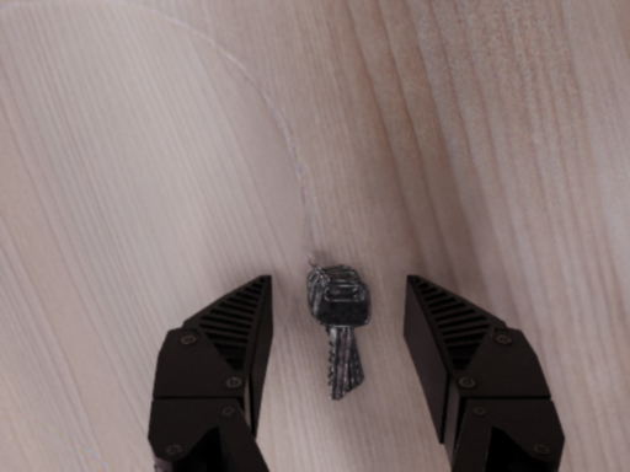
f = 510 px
- Report the depth value at the spot at pixel (202,363). (in millimeters)
= 147
- Looking at this photo, what's the depth of the spot at pixel (460,408), in millimeters?
= 134
- Estimate depth: the spot at pixel (183,402). (in millimeters)
= 130
